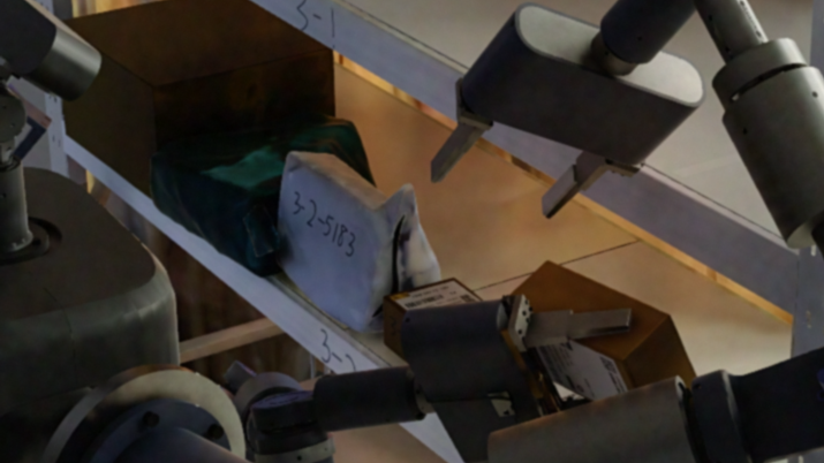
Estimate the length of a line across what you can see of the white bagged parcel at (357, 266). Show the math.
Physical span ≈ 15.8 cm
Edge pixels: (352, 328), (365, 179)
Apparent span = √((365 − 352)² + (328 − 179)²) = 150 px
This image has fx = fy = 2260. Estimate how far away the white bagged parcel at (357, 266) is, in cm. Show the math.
Depth = focal length × physical span ÷ apparent span = 2260 × 15.8 ÷ 150 = 238.1 cm
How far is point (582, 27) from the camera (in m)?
1.63
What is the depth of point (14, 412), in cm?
161.2
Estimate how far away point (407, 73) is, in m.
2.09
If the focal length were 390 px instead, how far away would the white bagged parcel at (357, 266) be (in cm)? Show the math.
Depth = focal length × physical span ÷ apparent span = 390 × 15.8 ÷ 150 = 41.1 cm
